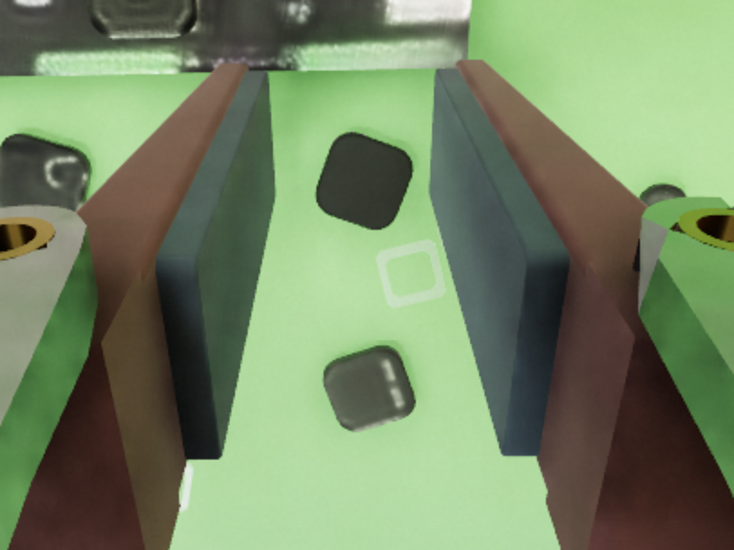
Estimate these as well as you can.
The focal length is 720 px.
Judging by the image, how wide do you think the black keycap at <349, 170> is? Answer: 0.015 meters
